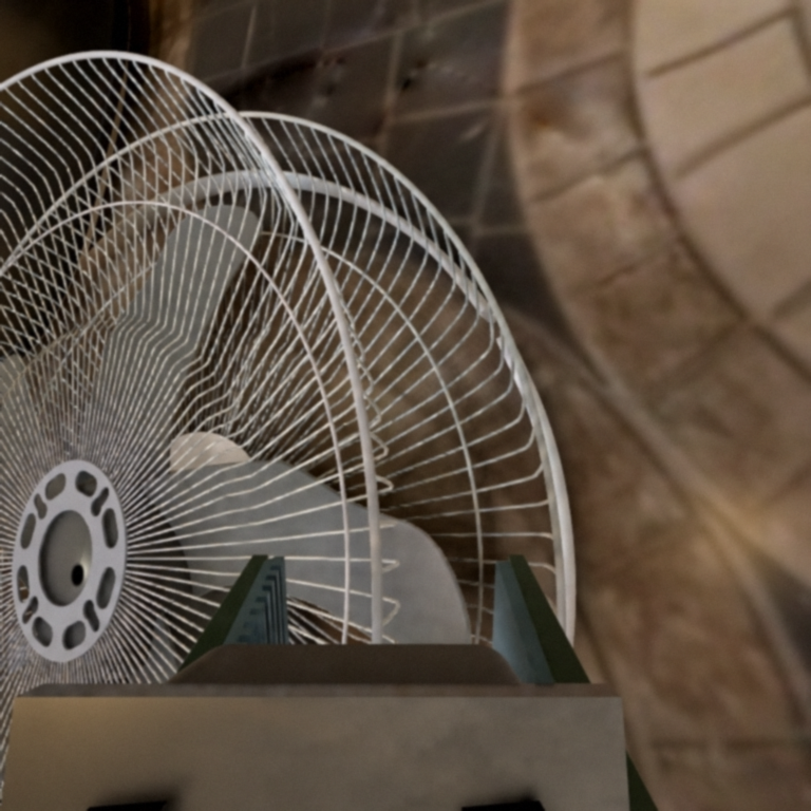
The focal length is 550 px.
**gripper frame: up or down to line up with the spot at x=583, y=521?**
down

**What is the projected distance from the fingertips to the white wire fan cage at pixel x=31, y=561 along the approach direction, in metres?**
0.136 m

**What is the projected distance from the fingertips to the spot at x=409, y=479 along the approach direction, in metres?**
0.122 m

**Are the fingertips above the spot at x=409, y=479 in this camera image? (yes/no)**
no

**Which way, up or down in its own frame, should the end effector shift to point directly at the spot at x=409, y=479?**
down

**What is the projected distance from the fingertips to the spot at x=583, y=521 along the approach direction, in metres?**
0.081 m

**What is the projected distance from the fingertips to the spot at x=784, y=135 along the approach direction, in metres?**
0.099 m

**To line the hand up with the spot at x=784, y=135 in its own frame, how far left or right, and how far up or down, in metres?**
right 0.138 m; up 0.122 m

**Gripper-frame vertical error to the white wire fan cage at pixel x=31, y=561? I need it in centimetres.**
down 6.4 cm

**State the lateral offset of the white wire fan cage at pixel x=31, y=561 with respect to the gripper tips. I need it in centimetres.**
left 18.1 cm

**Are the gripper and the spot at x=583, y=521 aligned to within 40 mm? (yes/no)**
no

